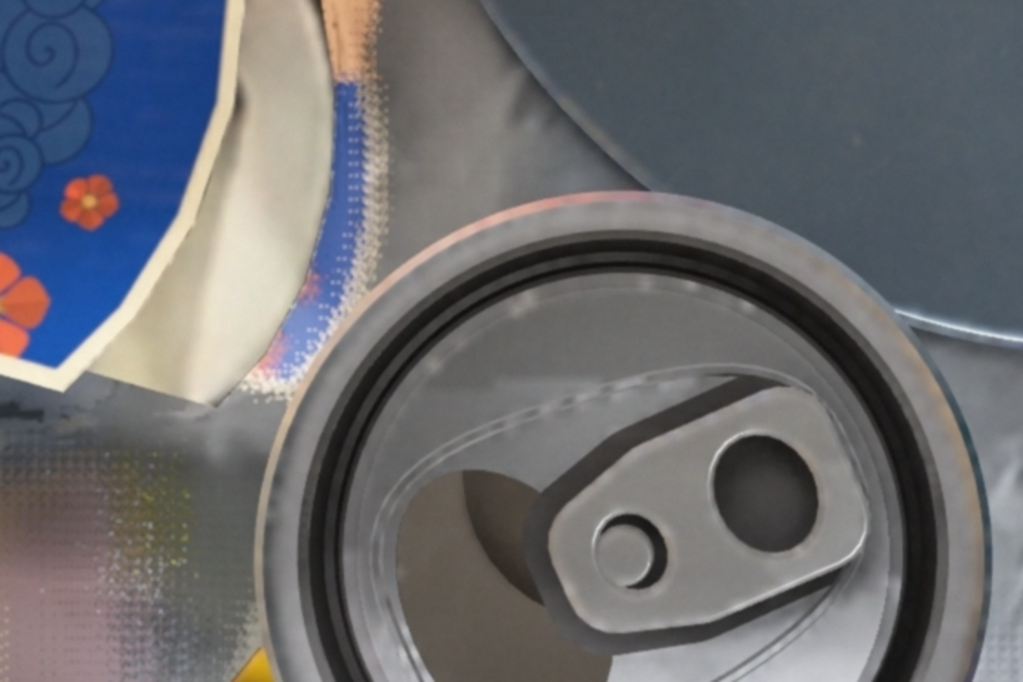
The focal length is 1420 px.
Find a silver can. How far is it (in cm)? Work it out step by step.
Position in the image: (693, 503)
Opposite edges: (256, 515), (990, 515)
Span in the image = 990 - 256 = 734 px
True span ≈ 5.1 cm
Depth = focal length * true span / span in the image = 1420 * 5.1 / 734 = 9.9 cm
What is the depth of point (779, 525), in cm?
10.2
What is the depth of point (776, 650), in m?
0.102
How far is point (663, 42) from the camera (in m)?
0.229
